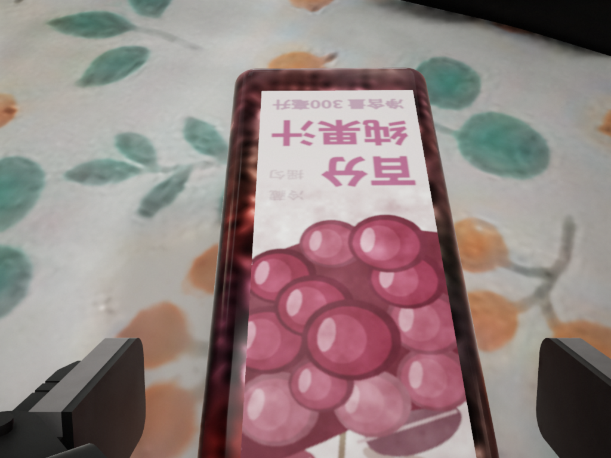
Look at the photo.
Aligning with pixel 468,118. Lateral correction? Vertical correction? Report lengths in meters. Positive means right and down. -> 0.058, -0.062
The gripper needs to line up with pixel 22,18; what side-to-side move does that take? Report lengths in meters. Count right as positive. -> -0.142
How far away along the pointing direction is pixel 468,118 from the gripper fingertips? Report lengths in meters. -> 0.110
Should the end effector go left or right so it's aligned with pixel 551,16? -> right
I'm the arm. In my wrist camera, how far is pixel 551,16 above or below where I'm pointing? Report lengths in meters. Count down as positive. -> -0.107
